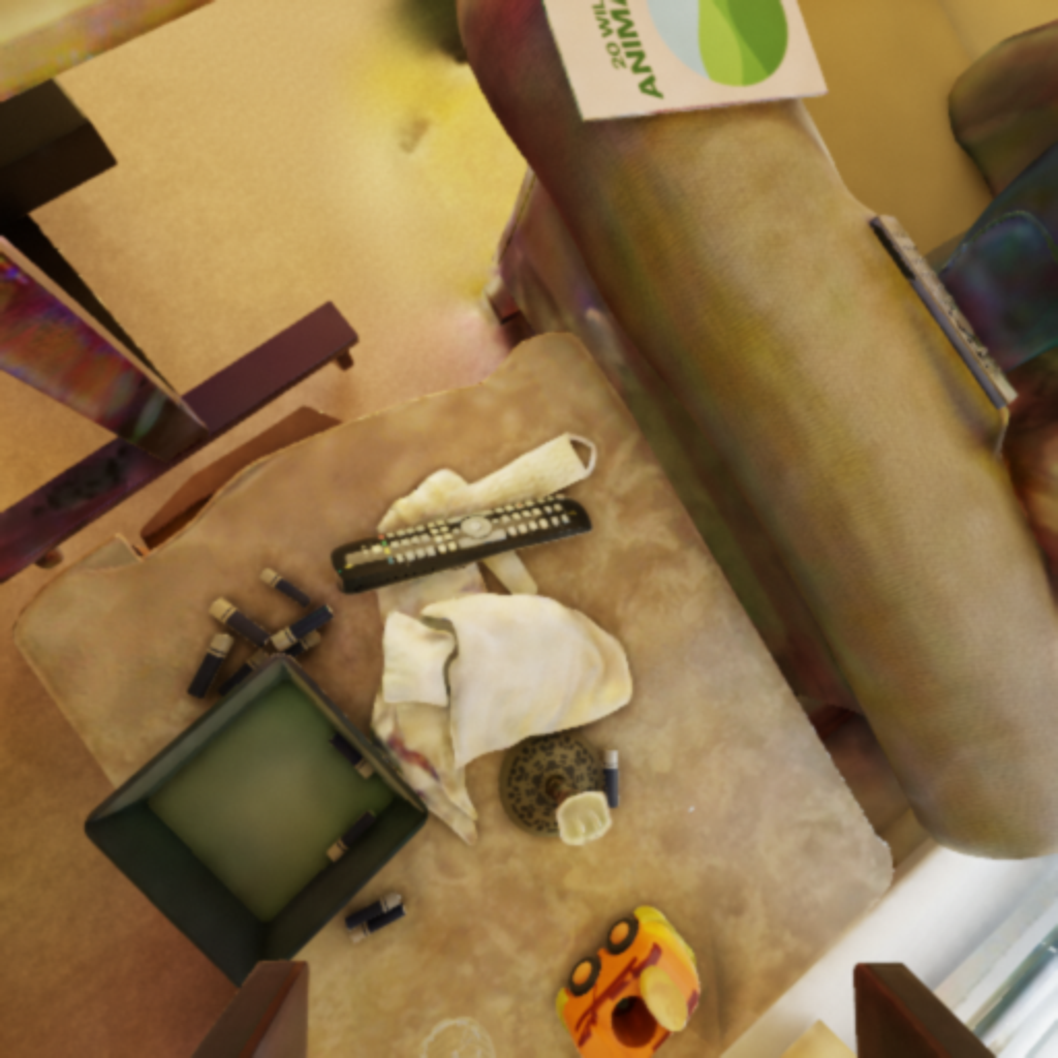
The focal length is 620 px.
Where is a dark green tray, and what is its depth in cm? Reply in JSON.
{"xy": [257, 881], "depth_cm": 48.2}
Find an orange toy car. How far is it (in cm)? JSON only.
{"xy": [651, 953], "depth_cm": 50.0}
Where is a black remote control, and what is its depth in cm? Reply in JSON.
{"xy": [556, 523], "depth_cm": 52.6}
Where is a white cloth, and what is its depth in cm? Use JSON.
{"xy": [567, 670], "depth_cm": 52.7}
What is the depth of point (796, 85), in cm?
50.3
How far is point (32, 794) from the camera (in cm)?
93.7
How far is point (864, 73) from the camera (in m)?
0.833
